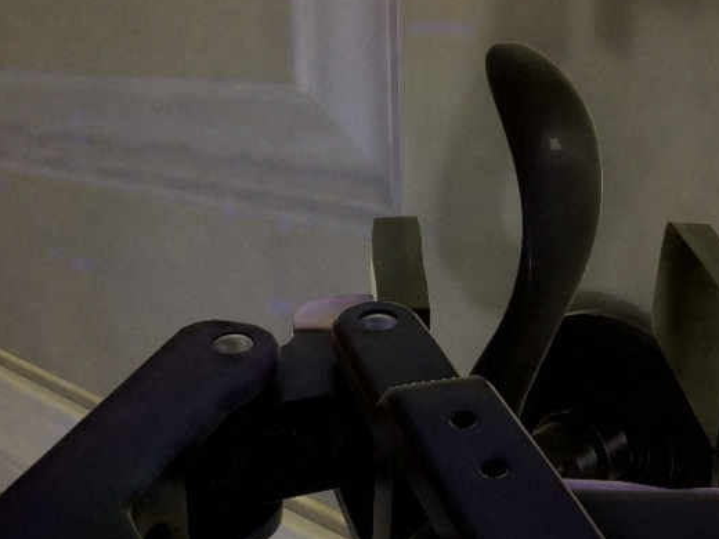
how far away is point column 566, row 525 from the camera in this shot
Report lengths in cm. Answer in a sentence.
The estimated depth of point column 566, row 525 from the camera is 8.2 cm.
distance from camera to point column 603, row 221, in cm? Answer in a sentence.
The distance from the camera to point column 603, row 221 is 24.1 cm.
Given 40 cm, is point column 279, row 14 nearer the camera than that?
yes
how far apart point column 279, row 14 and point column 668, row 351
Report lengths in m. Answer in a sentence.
Point column 668, row 351 lies at a distance from point column 279, row 14 of about 0.193 m.
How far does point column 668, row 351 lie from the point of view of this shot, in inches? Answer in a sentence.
Measured from the camera, point column 668, row 351 is 6.4 in away.
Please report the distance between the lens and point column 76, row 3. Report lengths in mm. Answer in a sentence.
In this image, the depth of point column 76, row 3 is roughly 399 mm.
